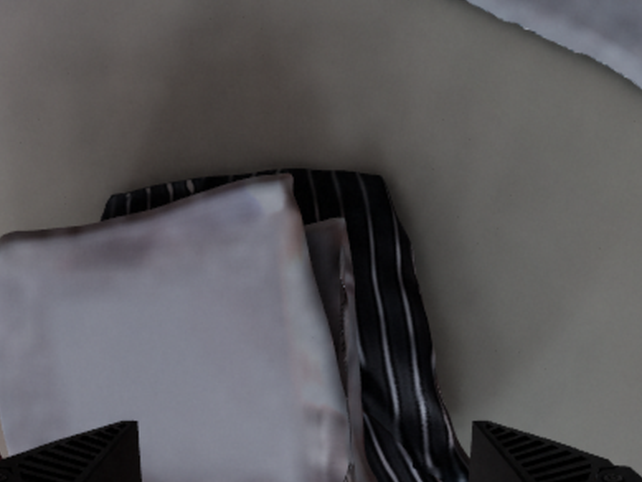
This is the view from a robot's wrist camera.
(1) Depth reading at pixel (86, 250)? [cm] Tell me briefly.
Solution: Depth: 34.5 centimeters.
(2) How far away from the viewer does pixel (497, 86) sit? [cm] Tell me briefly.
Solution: 39.3 centimeters or so.
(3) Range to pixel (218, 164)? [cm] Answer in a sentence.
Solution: It's 41.9 centimeters away.
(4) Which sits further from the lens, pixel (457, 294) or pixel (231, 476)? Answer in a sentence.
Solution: Pixel (457, 294) lies farther out.
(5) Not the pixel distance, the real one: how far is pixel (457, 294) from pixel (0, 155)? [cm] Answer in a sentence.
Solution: It's about 34.6 centimeters.
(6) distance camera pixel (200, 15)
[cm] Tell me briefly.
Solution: Close to 41.5 centimeters.
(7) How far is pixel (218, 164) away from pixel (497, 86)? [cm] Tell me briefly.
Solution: Just about 18.9 centimeters.
